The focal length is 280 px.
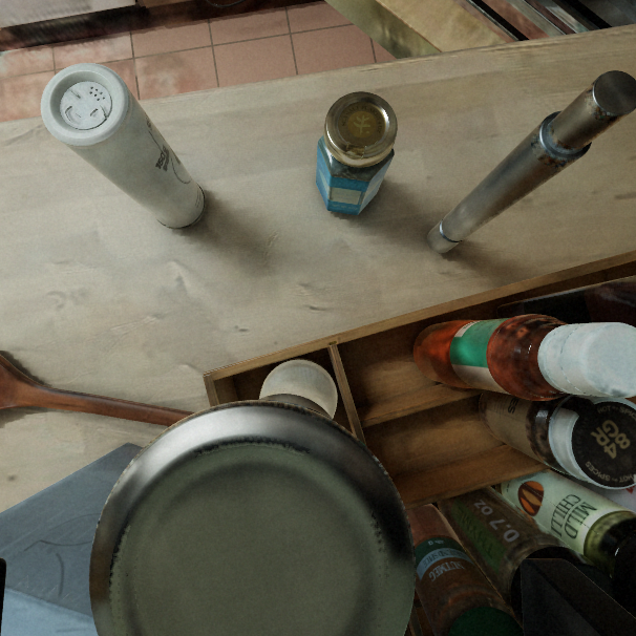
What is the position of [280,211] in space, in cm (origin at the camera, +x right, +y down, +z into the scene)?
(-3.6, -10.1, 26.6)

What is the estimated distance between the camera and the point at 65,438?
0.791ft

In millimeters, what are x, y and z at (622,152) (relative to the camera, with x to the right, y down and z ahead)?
(295, -159, 279)

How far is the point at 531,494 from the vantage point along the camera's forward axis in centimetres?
19.6

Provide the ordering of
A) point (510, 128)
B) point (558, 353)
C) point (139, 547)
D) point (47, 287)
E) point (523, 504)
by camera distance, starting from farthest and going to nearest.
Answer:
1. point (510, 128)
2. point (47, 287)
3. point (523, 504)
4. point (558, 353)
5. point (139, 547)

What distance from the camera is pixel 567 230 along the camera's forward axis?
0.270 metres

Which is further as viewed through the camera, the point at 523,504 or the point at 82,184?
the point at 82,184

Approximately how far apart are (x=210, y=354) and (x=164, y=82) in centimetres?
162.7

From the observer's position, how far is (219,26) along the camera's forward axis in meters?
1.312

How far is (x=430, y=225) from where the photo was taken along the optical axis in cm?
26.8

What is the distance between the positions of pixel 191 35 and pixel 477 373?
188.9 cm

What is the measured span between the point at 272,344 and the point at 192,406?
91 millimetres

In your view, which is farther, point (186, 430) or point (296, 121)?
point (296, 121)

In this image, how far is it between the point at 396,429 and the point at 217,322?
0.186 m

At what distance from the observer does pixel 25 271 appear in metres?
0.256

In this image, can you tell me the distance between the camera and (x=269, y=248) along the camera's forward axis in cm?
26.2

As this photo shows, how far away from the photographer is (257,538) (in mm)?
53
